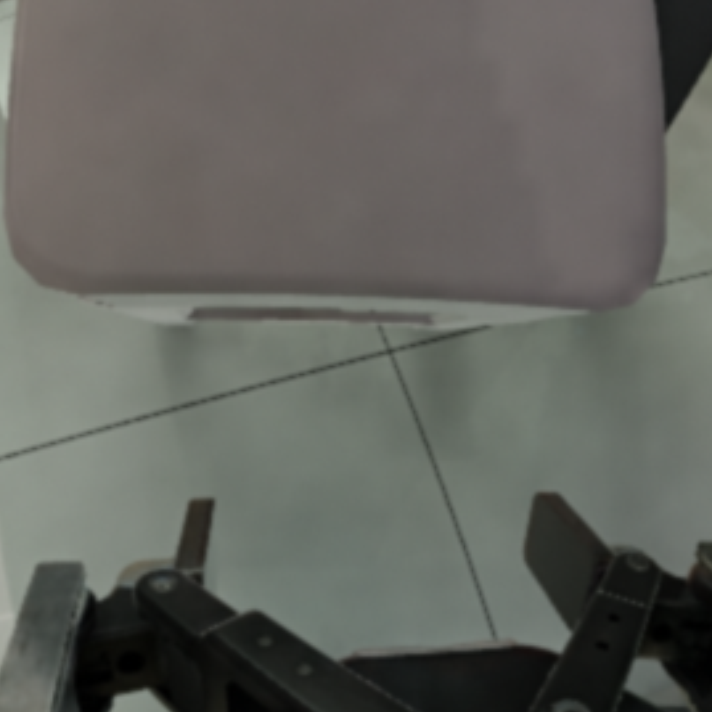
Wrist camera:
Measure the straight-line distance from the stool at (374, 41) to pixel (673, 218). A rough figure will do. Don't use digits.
Seventy-two centimetres.
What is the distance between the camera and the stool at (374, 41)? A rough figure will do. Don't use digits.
Twenty centimetres.
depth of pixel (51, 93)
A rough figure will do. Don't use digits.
Nineteen centimetres.
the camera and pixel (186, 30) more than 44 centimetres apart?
No.
